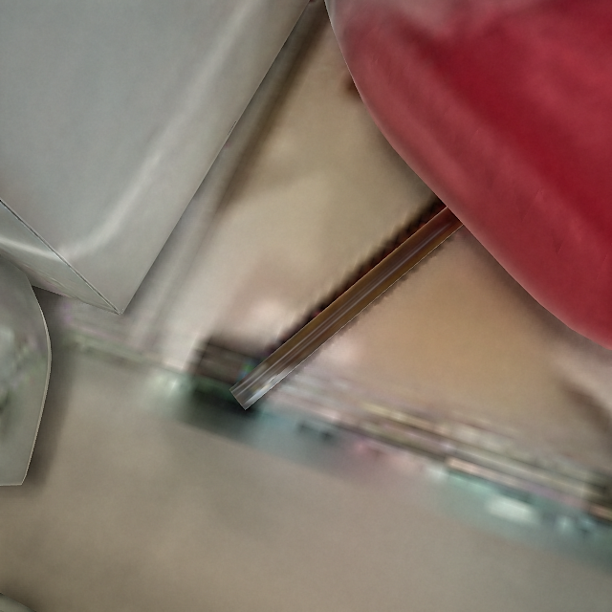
From where the picture was taken, the brown stick @ column 269, row 371 is about 14.1cm away.
The distance between the lens and the spot at pixel column 401, row 60 is 12.8cm.
From the viewpoint of this photo, the spot at pixel column 599, row 341 is 12.1cm away.
Between the spot at pixel column 142, row 157 and the spot at pixel column 473, row 158, the lens is nearest to the spot at pixel column 473, row 158.
Of the spot at pixel column 12, row 287 and the spot at pixel column 476, row 202, the shallower in depth is the spot at pixel column 476, row 202.
In this image, the depth of the spot at pixel column 32, row 251 is roughly 13.6cm.
